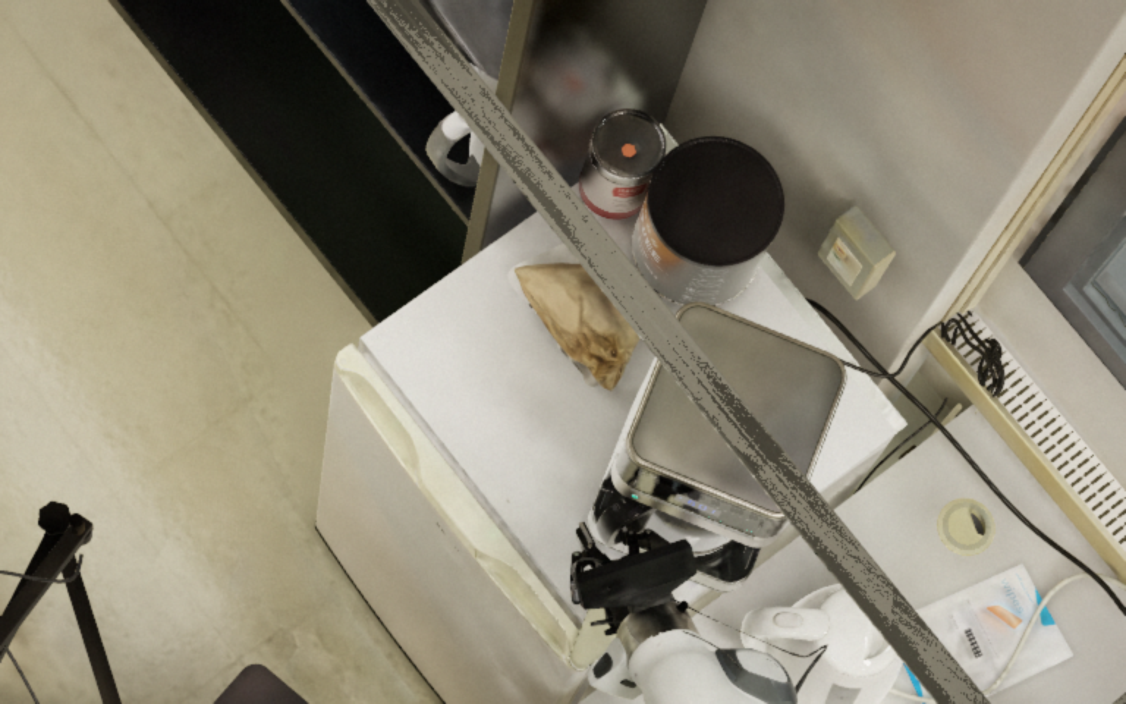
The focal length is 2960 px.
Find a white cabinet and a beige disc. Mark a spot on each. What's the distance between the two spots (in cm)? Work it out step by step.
White cabinet: at (439, 575), depth ≈ 374.2 cm
Beige disc: at (963, 536), depth ≈ 368.9 cm
Gap across the image ≈ 65.9 cm
Depth gap = 374.2 - 368.9 = 5.3 cm
Straight-line distance = √(gap across the image² + depth gap²) = √(65.9² + 5.3²) = 66.1 cm
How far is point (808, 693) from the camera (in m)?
3.473
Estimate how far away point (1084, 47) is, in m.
2.766
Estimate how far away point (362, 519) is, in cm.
395.5
